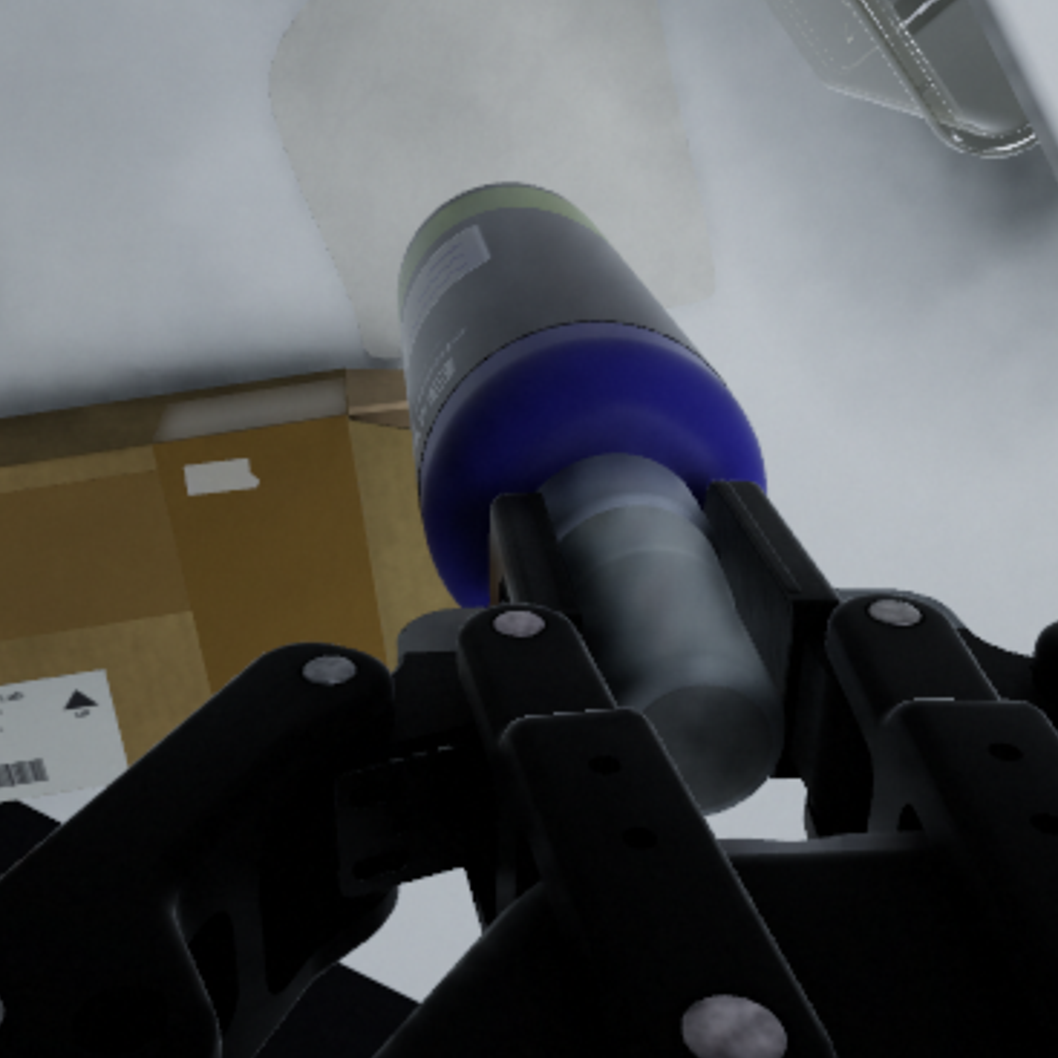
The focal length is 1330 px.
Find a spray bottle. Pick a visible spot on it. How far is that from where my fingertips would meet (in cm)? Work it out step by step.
Where the fingertips would meet: at (619, 553), depth ~ 17.5 cm
Spray bottle: at (534, 335), depth ~ 18.7 cm
Ahead = object depth - fingertip depth = 18.7 - 17.5 = 1.2 cm
Right of the fingertips ~ -1.0 cm
Down from the fingertips ~ -3.0 cm
Straight-line distance = sqrt(ahead**2 + right**2 + down**2) = sqrt(1.2**2 + (-1.0)**2 + (-3.0)**2) = 3.4 cm
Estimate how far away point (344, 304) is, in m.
0.466
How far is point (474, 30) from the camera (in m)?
0.432
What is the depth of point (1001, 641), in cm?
53.9
